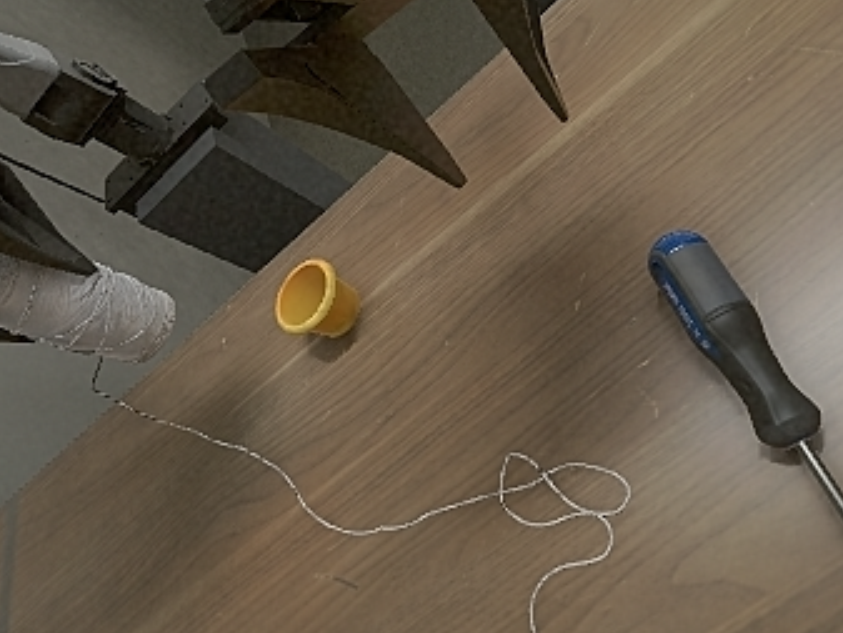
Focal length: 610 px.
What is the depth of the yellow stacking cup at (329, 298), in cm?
44.8
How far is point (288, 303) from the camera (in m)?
0.452
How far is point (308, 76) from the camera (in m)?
0.208
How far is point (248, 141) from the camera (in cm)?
77.4
